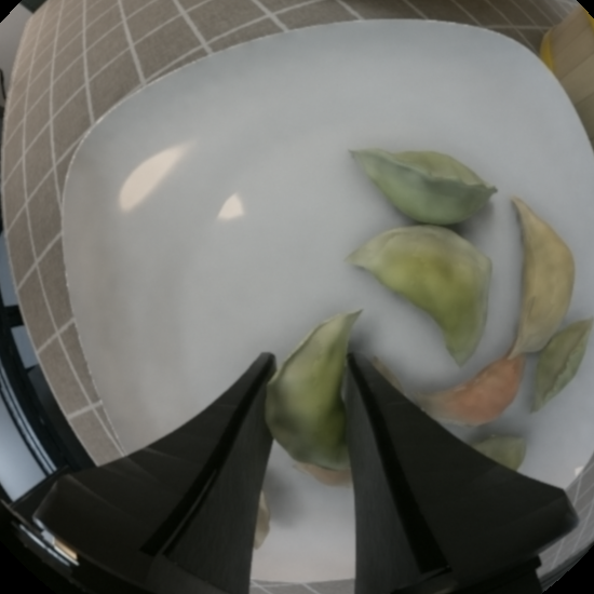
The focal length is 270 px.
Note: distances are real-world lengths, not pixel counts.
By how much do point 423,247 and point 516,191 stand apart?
6.3cm

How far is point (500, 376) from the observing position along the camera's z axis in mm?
77

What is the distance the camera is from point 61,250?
0.374 ft

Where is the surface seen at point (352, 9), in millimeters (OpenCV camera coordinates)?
(30, -155, 85)

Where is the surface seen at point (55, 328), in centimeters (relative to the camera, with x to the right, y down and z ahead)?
(-14.7, 2.2, 12.0)

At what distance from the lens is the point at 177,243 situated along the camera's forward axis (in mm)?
98

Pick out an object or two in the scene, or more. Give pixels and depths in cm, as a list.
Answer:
- large green dumpling [450,295]: 6.9 cm
- orange pink dumpling [495,383]: 7.7 cm
- pale yellow dumpling [551,265]: 6.6 cm

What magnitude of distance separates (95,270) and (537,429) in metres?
0.224

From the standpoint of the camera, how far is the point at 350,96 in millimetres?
84

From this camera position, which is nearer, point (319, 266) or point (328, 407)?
point (328, 407)

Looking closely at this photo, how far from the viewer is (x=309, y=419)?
6.8cm

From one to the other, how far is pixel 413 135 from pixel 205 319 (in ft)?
0.357

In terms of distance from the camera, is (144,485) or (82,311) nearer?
(144,485)

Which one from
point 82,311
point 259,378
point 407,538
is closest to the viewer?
point 407,538

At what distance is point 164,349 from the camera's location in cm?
10.2

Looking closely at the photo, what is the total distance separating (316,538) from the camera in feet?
0.344

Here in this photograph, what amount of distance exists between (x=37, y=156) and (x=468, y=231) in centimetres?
26.3

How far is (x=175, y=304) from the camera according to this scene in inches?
3.99
